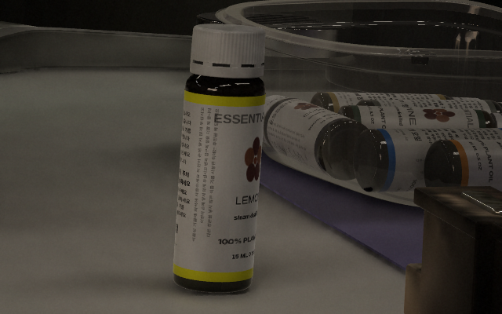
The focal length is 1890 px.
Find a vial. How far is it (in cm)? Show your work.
Location: (207, 200)
Opposite edges: (210, 292), (230, 24)
Span in pixels = √((230 - 210)² + (292 - 24)²) = 269 px
True span ≈ 7.9 cm
Distance from the camera = focal length × true span / span in pixels = 1890 × 7.9 / 269 = 55.5 cm
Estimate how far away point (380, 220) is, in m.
0.673
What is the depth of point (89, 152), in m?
0.799
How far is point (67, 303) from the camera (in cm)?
53.7
